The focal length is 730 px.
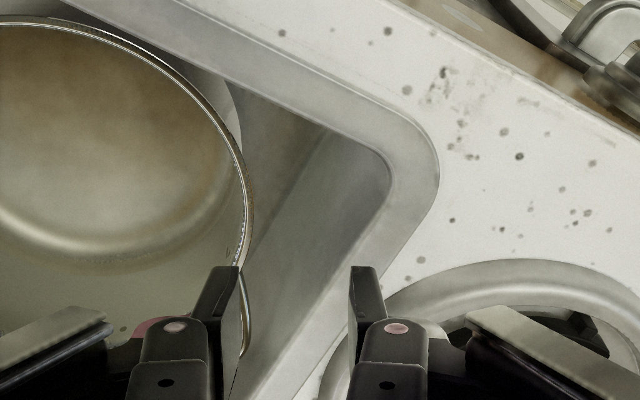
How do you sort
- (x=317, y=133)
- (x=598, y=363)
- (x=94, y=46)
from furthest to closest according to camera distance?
(x=317, y=133), (x=94, y=46), (x=598, y=363)

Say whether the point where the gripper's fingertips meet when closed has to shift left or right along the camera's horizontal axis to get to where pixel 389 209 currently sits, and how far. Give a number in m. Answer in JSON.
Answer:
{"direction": "right", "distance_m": 0.028}

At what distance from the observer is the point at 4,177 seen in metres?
0.294

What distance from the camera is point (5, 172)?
293mm

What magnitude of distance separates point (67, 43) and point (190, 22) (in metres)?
0.092

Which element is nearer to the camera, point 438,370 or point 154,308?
point 438,370

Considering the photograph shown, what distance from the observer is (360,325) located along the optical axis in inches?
5.77

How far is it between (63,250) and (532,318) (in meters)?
0.193

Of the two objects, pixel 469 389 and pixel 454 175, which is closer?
pixel 469 389

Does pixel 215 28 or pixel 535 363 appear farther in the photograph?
pixel 215 28

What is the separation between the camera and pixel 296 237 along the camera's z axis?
11.16 inches

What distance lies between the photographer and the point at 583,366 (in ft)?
0.376

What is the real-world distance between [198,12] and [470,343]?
0.384 feet

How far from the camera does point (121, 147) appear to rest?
11.43 inches

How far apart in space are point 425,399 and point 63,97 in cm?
21.7

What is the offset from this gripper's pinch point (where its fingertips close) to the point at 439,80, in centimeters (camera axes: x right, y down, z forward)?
(4.1, -6.1, 2.8)

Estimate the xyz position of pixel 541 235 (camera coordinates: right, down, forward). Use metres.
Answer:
(0.074, 0.012, 0.244)

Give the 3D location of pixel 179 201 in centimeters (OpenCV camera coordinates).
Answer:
(-5.9, 0.1, 30.5)

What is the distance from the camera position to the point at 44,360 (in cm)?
12.2

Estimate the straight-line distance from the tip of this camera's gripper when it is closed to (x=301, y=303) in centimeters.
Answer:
7.6

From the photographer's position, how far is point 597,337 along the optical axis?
0.250m

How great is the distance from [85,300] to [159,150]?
0.067 m

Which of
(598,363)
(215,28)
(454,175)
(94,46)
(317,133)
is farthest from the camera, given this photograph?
(317,133)

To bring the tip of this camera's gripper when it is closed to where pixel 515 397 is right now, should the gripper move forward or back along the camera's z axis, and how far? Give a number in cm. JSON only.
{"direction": "back", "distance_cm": 5.8}

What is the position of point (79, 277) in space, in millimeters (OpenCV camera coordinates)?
(-100, 32, 301)

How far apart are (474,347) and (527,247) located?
124mm

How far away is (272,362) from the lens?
26.5 centimetres
